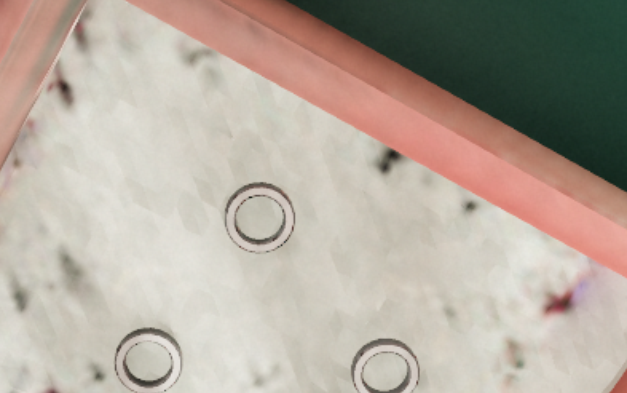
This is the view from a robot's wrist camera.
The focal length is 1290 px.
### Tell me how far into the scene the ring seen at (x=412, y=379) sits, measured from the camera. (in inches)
8.3 inches.

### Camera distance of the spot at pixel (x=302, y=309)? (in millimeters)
210 millimeters.

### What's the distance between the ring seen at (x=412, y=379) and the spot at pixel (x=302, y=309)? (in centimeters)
2.1 centimeters.

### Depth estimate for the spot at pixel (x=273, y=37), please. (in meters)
0.130 meters.

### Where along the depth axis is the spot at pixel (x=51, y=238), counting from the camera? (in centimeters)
20.4 centimeters.

